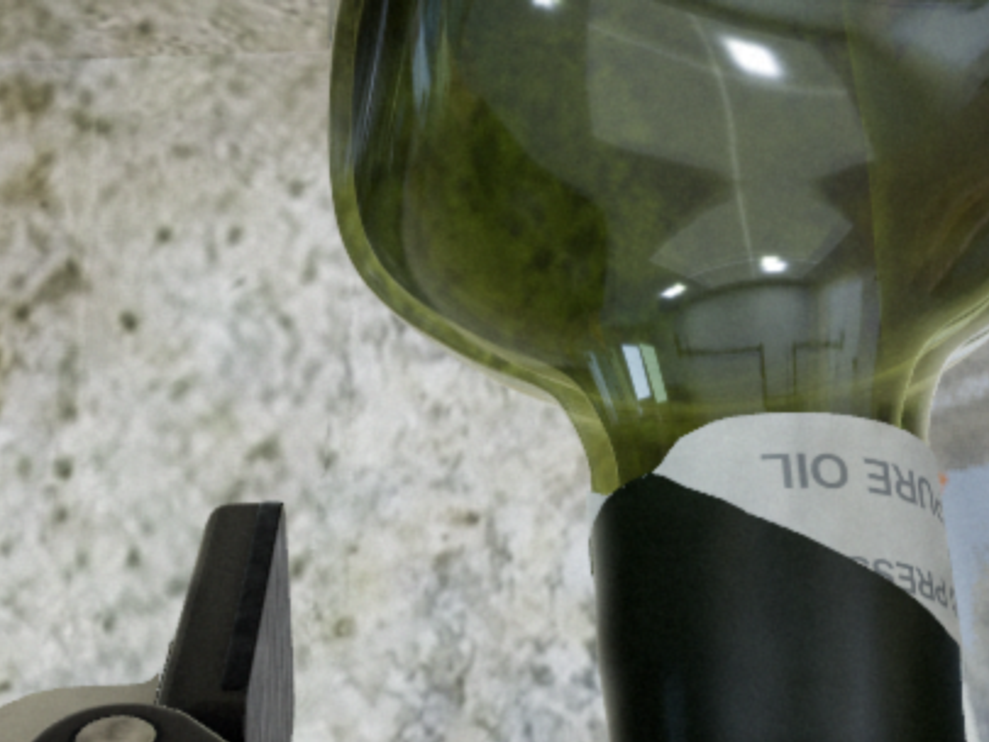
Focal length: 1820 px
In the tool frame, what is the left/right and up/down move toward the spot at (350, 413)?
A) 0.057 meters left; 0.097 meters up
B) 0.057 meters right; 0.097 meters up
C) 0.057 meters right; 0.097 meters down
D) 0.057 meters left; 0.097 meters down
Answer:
D
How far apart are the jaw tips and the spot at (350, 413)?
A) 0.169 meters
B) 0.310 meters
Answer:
B
